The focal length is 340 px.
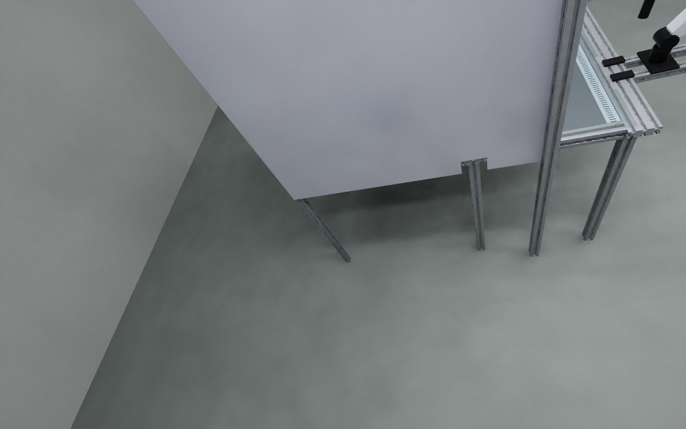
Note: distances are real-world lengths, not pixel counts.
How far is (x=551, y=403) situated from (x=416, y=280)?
0.78 m

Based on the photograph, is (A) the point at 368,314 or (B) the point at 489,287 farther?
(A) the point at 368,314

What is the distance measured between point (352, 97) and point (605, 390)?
1.51 meters

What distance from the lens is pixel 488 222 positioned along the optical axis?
1.92 m

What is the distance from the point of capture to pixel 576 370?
4.627ft

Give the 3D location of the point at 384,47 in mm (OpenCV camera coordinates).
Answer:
(116, -462, 933)

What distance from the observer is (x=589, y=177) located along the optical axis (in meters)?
1.85

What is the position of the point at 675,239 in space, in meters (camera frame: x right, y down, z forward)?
(1.525, 0.115, 1.542)

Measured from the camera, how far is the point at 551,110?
3.302 ft

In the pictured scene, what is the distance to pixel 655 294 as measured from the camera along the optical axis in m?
1.46

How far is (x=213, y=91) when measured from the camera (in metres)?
1.11

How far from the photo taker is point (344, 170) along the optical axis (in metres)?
1.38

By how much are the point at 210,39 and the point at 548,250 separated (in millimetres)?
1753

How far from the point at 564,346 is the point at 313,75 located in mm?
1521

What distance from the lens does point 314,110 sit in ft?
3.73

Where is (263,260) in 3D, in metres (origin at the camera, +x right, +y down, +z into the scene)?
(-0.558, 0.323, 2.366)

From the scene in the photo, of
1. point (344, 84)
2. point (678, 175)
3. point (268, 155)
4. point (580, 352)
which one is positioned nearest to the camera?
point (344, 84)

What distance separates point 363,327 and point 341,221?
747mm

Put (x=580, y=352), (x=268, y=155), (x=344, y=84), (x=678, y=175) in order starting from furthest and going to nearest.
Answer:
(x=678, y=175), (x=580, y=352), (x=268, y=155), (x=344, y=84)

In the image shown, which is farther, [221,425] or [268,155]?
[221,425]

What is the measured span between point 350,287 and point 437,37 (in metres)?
1.45

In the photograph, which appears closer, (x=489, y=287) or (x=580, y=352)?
(x=580, y=352)

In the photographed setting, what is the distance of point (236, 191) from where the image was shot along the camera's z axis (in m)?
2.91
